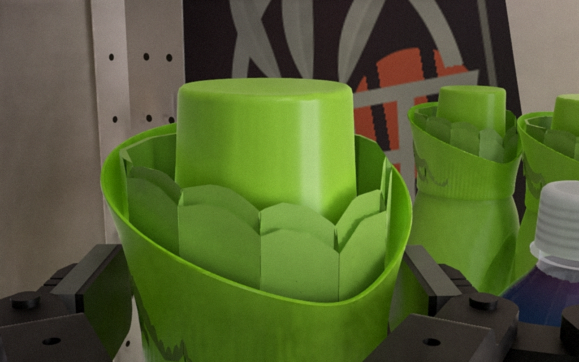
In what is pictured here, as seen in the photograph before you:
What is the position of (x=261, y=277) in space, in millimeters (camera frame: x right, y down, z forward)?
(-5, 17, 124)

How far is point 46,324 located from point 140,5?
0.51 metres

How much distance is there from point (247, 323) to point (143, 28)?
0.49 meters

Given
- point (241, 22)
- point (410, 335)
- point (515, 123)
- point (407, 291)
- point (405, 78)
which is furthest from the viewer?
point (241, 22)

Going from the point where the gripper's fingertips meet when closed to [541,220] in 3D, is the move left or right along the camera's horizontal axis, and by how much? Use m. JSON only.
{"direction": "right", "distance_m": 0.098}

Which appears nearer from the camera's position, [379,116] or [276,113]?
[276,113]

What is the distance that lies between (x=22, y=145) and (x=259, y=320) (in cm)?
44.2

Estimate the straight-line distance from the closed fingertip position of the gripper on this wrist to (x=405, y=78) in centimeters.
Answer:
38.9

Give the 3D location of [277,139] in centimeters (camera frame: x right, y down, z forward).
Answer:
(-0.2, -0.8, 12.5)

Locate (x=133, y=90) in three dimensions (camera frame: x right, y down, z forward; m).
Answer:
(-0.135, -0.079, 0.596)

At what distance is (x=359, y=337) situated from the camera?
5.28 inches

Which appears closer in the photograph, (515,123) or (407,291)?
(407,291)

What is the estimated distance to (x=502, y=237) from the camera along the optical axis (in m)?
0.37

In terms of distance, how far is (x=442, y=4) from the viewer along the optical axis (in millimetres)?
510

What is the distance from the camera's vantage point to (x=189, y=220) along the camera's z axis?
0.12 metres

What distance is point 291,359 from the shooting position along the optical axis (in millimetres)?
128

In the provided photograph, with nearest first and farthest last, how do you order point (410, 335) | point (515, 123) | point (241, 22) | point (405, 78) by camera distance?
point (410, 335) < point (515, 123) < point (405, 78) < point (241, 22)

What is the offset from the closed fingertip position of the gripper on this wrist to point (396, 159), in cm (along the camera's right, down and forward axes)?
(9.1, -4.2, 37.4)

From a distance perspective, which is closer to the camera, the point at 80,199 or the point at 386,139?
the point at 386,139

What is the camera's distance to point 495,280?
1.244ft

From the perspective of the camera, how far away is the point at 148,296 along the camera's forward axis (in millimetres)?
133

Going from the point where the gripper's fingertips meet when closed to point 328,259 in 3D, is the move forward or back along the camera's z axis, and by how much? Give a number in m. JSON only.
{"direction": "back", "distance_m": 0.039}

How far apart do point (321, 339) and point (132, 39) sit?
0.50 metres

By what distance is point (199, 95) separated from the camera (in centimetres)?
12.8

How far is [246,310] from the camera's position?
0.12 m
